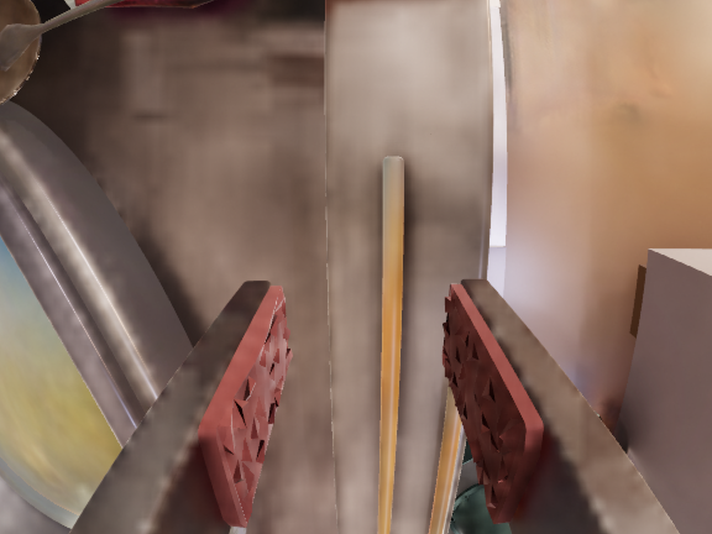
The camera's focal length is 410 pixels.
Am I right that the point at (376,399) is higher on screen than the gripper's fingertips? No.
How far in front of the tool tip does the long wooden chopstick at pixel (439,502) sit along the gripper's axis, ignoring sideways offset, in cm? 6.4 cm.
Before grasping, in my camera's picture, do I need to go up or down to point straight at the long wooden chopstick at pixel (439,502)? Down.
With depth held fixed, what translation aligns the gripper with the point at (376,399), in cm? Right 0.7 cm, down 8.2 cm.
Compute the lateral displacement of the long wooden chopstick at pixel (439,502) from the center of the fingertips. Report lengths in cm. Right 4.1 cm.
